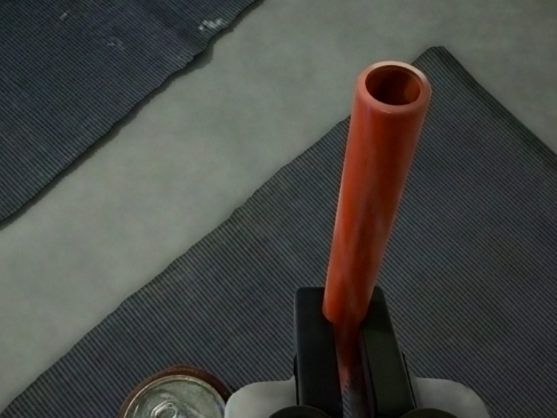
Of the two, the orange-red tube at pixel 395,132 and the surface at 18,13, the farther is the surface at 18,13.
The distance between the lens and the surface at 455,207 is 0.466 m.
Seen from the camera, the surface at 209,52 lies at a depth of 0.498 m.
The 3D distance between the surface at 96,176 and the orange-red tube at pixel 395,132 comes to 0.421 m.
